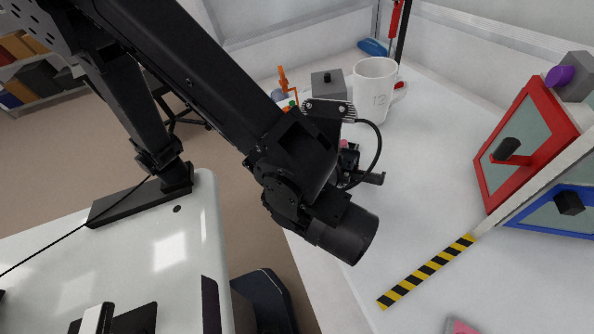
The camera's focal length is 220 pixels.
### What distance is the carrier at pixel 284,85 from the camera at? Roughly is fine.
Roughly 50 centimeters.

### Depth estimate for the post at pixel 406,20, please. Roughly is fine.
Roughly 47 centimeters.

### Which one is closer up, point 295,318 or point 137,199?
Point 137,199.

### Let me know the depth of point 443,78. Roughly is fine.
Roughly 66 centimeters.

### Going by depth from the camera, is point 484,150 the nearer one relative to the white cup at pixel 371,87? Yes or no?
Yes.

